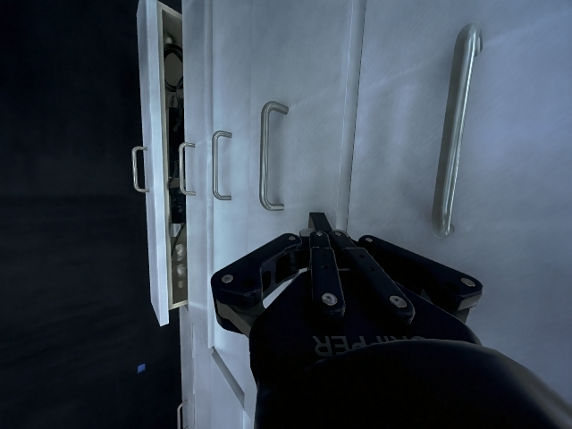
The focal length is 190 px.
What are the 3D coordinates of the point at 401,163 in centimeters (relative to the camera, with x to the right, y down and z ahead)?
(8.2, -3.6, 13.5)

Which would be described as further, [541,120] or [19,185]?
[19,185]

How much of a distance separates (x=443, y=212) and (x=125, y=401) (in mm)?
1064

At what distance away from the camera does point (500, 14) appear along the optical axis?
9.9 centimetres

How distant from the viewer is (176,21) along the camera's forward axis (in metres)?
0.44

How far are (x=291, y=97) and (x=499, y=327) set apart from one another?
0.23 m

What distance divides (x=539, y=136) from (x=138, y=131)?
31.43 inches

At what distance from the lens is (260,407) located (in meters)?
0.05

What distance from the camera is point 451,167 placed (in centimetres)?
9.4

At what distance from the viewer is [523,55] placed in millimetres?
94

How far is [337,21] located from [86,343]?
93.5 centimetres

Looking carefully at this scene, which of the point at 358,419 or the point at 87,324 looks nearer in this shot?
the point at 358,419

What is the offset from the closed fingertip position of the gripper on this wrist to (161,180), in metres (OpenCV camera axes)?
(-0.311, -0.083, 0.265)

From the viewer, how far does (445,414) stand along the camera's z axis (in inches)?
1.12

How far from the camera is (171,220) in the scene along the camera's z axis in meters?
0.53

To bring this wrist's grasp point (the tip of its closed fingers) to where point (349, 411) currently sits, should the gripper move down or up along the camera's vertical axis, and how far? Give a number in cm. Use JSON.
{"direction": "down", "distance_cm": 2.6}

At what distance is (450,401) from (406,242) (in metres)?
0.12

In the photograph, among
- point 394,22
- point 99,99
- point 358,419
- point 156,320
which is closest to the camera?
point 358,419

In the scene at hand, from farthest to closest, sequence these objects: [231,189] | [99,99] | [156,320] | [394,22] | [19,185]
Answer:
1. [156,320]
2. [99,99]
3. [19,185]
4. [231,189]
5. [394,22]

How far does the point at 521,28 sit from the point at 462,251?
0.382 feet

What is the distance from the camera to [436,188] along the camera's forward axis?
9.9cm

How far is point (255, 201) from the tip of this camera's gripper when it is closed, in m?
0.11

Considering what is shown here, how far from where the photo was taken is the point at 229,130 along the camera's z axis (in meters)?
0.31

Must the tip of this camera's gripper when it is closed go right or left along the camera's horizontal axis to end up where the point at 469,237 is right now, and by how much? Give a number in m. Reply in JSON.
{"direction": "right", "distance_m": 0.081}

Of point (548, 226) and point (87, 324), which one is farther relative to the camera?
point (87, 324)

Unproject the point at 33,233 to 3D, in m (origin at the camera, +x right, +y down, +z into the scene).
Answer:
(-0.634, 0.048, 0.481)

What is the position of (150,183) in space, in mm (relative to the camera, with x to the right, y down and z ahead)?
(-326, -74, 461)
